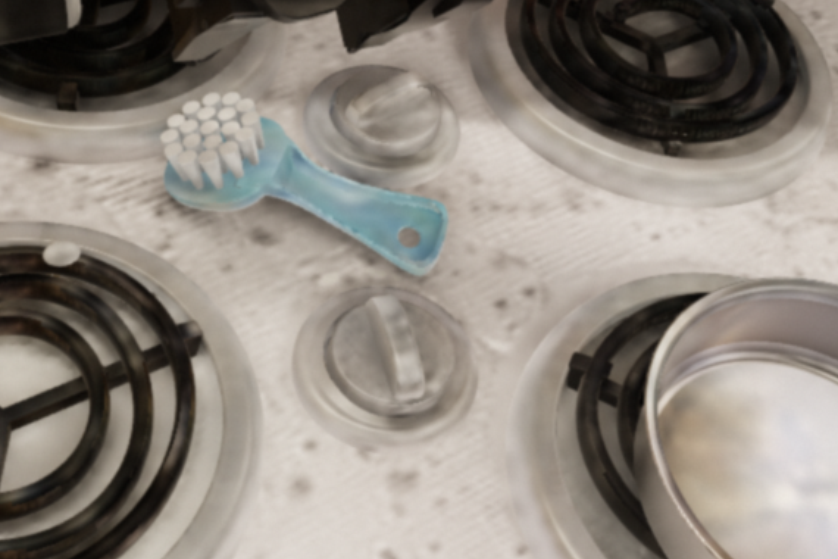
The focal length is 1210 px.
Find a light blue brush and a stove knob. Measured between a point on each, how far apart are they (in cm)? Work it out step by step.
Light blue brush: at (202, 169), depth ~ 37.2 cm
Stove knob: at (371, 364), depth ~ 33.4 cm
Gap in the image plane ~ 7.4 cm
Depth gap = 37.2 - 33.4 = 3.8 cm
Total distance = sqrt(gap in the image plane**2 + depth gap**2) = sqrt(7.4**2 + 3.8**2) = 8.3 cm
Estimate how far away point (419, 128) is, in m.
0.396
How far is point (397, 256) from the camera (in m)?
0.367
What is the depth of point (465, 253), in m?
0.381
